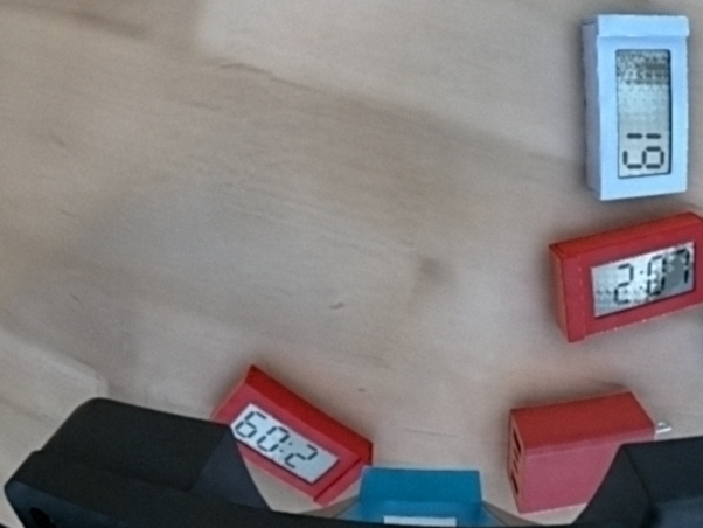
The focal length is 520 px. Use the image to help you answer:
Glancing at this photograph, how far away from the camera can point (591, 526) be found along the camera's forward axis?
0.121 feet

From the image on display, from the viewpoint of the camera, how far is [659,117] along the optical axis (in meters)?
0.143

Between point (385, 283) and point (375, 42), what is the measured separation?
0.272 feet

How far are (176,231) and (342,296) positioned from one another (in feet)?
0.214

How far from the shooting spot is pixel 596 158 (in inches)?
5.99

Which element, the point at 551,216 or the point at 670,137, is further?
the point at 551,216

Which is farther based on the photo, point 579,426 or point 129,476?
point 579,426

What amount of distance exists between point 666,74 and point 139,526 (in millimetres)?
176

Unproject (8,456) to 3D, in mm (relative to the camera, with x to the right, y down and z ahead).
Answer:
(-200, 114, 244)

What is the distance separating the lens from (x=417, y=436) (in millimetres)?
210

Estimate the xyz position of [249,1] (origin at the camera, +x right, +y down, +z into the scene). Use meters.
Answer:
(-0.037, -0.084, 0.154)

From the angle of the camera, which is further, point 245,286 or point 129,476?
point 245,286

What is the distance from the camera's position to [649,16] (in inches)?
5.06

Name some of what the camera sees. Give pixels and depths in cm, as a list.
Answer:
- red timer (264,417): 19.5 cm
- white timer (646,136): 14.6 cm

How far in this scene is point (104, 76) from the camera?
0.166 meters

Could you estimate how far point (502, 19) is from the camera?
0.489 feet

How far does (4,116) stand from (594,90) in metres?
0.222

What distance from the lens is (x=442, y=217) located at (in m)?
0.175
